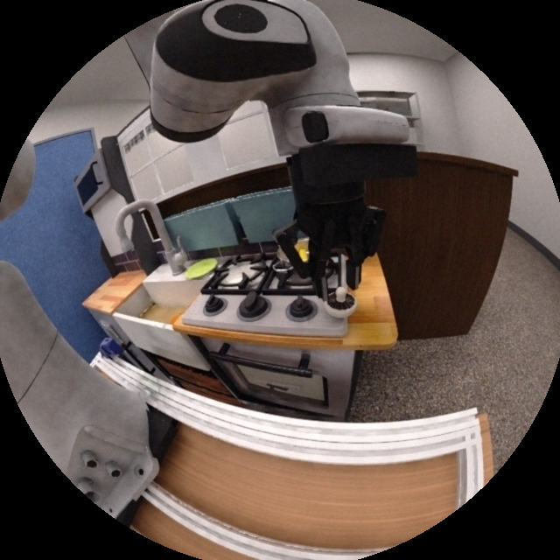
(1) Compare the surface at (376, 318) with the rectangular panel @ (86, 186): which one is closer to the camera? Reply in plain English.
Solution: The surface at (376, 318), by the look of it.
(2) For the stove knob @ (248, 311) and the faucet @ (162, 231), whose distance to the camera is larger? Reply in plain English.
Solution: The farther one is the faucet.
(3) How much more distant from the viewpoint is the surface at (442, 247) than the surface at (131, 412)? Reply in plain English.
Solution: The gap is 35.0cm.
(4) Which is closer to the camera if you compare the green plate @ (199, 269) and the surface at (181, 429)? Reply in plain English.
Solution: It looks like the surface at (181, 429) is nearer.
(5) closest to cam between the surface at (115, 288) and the surface at (123, 420)? Reply in plain English.
Solution: Looks like the surface at (123, 420).
